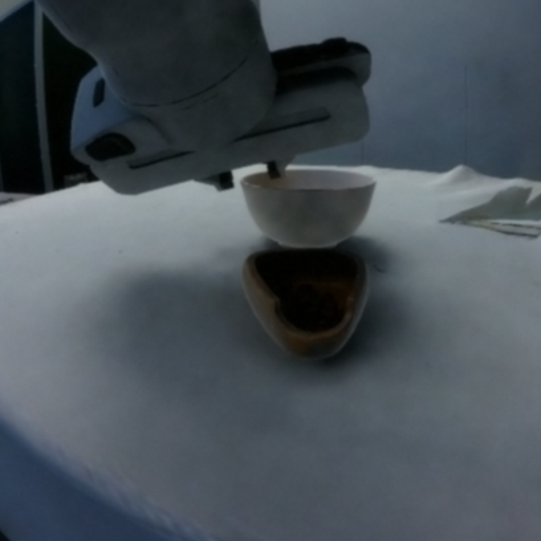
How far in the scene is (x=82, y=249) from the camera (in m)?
0.322

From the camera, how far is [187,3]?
0.350ft

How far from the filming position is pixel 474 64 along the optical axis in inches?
41.46

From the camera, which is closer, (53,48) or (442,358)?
(442,358)

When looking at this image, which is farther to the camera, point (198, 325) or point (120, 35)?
point (198, 325)

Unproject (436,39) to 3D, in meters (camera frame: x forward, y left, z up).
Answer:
(1.070, -0.622, 0.797)

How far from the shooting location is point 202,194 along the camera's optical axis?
559 mm

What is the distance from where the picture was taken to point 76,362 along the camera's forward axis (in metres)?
0.165

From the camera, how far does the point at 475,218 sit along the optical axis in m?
0.376

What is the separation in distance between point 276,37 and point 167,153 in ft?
4.438

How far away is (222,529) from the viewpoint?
3.66 inches

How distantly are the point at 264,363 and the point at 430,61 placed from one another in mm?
1353

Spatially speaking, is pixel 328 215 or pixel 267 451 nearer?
pixel 267 451

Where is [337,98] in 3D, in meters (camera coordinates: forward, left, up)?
(0.207, -0.042, 0.102)

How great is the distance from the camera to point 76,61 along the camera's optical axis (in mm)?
1479

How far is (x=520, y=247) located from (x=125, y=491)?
36.2 cm

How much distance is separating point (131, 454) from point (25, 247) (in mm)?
306
